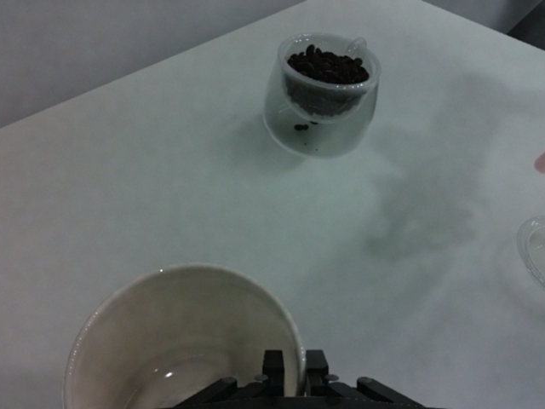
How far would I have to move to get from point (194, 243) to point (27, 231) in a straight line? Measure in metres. 0.119 metres.
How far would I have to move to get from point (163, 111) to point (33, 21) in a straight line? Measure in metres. 0.129 metres.
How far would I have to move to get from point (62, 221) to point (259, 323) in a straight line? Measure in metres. 0.203 metres.
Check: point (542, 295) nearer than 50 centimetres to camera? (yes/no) Yes.
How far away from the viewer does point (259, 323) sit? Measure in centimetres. 18.9 centimetres.
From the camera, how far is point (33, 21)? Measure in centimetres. 37.2 centimetres.
